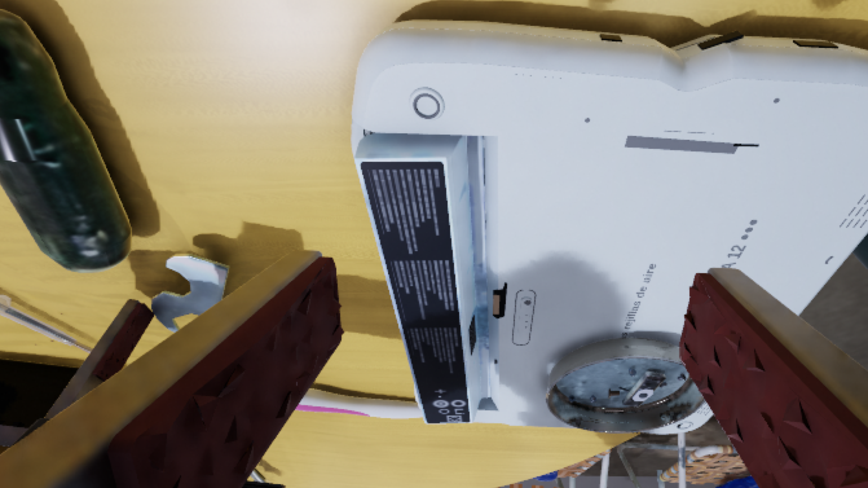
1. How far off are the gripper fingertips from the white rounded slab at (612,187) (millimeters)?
approximately 98 mm
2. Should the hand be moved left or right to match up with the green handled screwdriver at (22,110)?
left
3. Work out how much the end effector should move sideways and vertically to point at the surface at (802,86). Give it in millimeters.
89 mm right / 36 mm up
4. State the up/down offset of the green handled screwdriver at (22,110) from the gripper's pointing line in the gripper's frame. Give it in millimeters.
28 mm up
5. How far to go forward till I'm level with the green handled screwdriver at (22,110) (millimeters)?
approximately 82 mm
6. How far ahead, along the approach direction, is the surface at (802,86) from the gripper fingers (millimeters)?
approximately 76 mm
